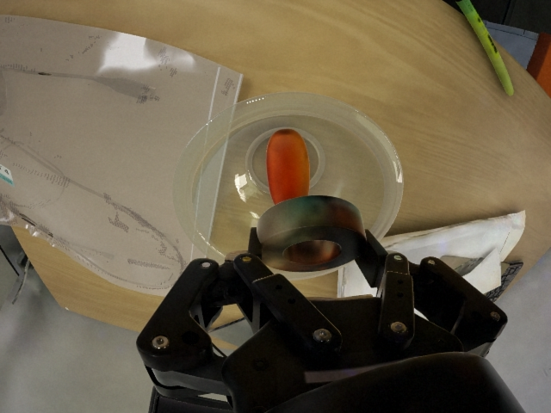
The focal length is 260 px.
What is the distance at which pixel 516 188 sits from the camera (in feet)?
0.91

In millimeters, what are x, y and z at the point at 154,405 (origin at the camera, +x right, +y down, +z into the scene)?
(-142, 235, 224)

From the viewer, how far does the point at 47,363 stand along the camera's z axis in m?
0.41

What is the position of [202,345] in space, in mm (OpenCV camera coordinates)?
(-22, 41, 69)

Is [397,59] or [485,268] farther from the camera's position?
[485,268]

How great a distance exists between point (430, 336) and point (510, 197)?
0.38m

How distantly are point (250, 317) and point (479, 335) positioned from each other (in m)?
0.10

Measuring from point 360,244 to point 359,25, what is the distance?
0.567ft

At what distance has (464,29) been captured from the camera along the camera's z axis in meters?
0.16

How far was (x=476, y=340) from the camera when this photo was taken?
0.243 ft

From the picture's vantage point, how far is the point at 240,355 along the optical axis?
6.9 centimetres

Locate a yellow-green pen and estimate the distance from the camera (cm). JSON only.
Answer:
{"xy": [495, 61], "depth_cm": 16.5}

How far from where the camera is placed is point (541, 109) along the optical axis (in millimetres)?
197

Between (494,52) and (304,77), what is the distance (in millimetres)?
195

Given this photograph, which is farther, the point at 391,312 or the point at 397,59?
the point at 397,59

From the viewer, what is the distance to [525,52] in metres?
0.31

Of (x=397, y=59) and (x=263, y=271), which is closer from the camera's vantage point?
(x=263, y=271)

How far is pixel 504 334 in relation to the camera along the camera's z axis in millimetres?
487
